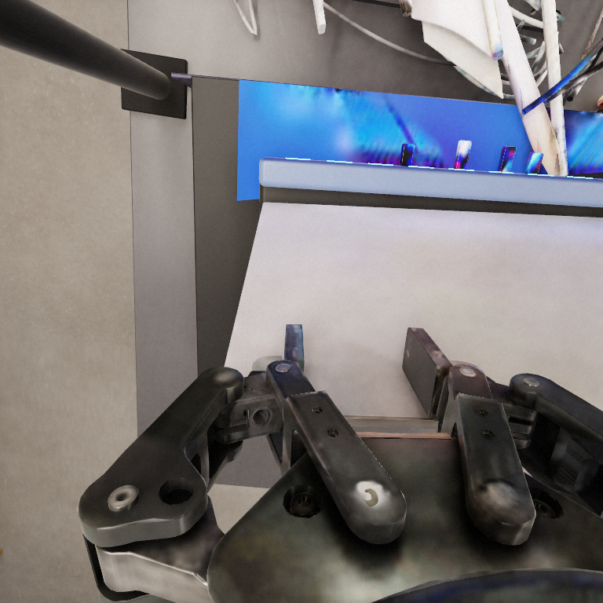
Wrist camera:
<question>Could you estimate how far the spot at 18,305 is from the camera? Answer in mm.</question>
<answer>1328 mm</answer>
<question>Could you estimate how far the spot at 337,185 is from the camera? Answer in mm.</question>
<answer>358 mm</answer>
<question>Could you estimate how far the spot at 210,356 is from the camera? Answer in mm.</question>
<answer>462 mm</answer>
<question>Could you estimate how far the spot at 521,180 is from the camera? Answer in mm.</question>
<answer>359 mm</answer>
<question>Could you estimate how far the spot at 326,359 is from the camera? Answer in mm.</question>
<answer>178 mm</answer>
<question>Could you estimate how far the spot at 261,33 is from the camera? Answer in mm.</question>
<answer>415 mm</answer>
